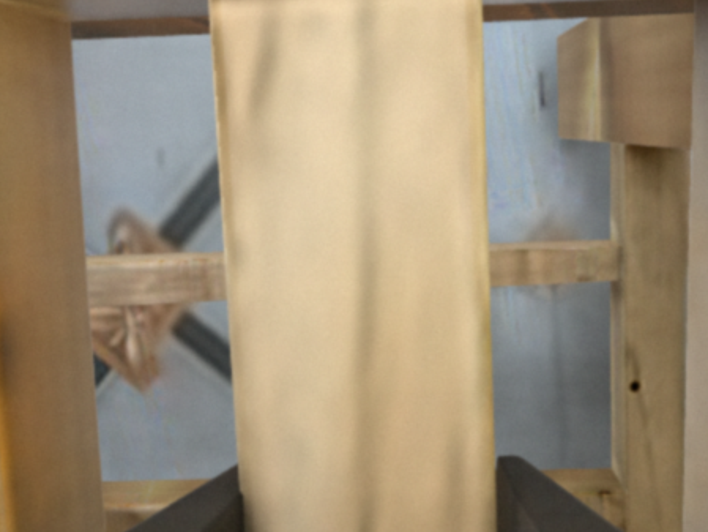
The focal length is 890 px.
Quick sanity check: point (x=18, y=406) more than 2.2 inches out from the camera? yes
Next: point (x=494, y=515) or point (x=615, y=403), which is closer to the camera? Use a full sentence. When point (x=494, y=515) and point (x=615, y=403) are compared by distance to the camera, the closer is point (x=494, y=515).
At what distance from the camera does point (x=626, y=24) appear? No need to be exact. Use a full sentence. Measured from the camera, point (x=626, y=24) is 13 inches away.
